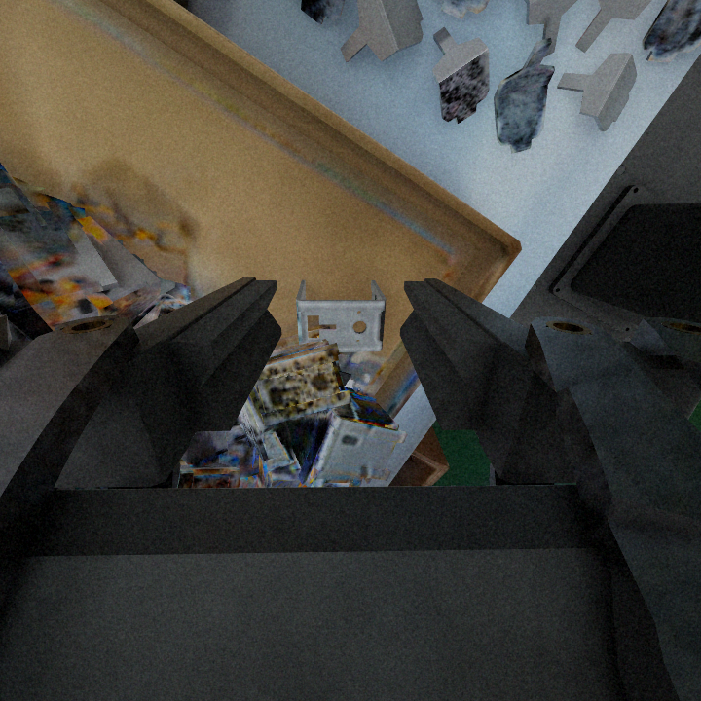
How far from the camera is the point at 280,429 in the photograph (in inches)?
4.19

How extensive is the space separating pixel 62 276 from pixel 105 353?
0.265 feet

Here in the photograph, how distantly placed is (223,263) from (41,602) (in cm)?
12.8

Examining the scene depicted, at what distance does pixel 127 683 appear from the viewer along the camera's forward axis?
0.014 metres

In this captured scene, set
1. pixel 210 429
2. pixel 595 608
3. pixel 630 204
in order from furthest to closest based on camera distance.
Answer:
pixel 630 204
pixel 210 429
pixel 595 608

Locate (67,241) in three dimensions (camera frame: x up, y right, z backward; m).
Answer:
(0.034, -0.089, -0.092)

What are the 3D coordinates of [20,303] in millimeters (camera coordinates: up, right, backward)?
(19, -129, -115)

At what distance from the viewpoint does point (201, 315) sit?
0.066 metres

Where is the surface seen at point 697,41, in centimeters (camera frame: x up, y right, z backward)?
(11.7, 13.2, -10.7)

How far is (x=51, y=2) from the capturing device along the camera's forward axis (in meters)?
0.091

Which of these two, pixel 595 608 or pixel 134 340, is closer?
pixel 595 608

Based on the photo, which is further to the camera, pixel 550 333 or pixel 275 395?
pixel 275 395

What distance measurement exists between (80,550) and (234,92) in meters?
0.134

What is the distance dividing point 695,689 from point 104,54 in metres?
0.168

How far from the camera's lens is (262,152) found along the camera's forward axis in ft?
0.362

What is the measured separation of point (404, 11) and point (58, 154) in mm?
136

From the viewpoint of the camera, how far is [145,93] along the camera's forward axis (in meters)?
0.101

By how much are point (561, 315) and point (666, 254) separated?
0.165 meters

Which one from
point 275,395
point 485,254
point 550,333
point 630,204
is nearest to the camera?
point 550,333

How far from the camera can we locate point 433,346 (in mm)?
81

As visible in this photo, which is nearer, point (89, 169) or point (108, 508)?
point (108, 508)

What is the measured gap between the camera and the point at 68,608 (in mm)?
17

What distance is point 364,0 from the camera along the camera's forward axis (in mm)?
100
